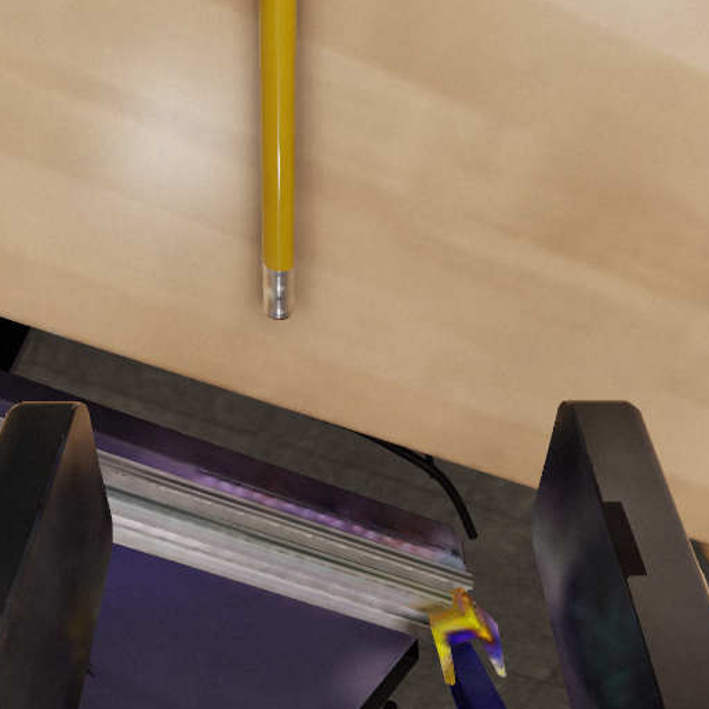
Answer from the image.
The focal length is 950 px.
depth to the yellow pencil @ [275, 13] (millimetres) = 193
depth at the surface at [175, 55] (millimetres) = 206
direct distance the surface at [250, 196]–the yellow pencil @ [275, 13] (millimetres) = 47
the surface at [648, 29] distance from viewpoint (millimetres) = 204
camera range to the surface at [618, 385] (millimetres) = 262
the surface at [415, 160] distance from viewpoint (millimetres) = 222
